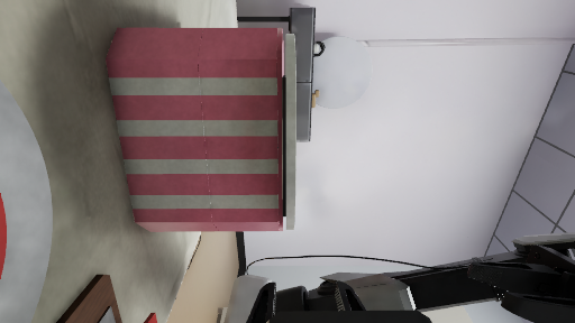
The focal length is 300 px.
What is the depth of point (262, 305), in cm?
14.1
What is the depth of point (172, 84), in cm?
24.6
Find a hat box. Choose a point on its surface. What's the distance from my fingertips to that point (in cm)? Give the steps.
Where the fingertips would meet: at (305, 289), depth ≈ 15.8 cm
Hat box: at (207, 107), depth ≈ 25.1 cm
Ahead = object depth - fingertip depth = 25.1 - 15.8 = 9.3 cm
Right of the fingertips ≈ -7.7 cm
Down from the fingertips ≈ -11.4 cm
Distance = √(ahead² + right² + down²) = √(9.3² + (-7.7)² + (-11.4)²) = 16.6 cm
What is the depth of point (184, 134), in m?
0.259
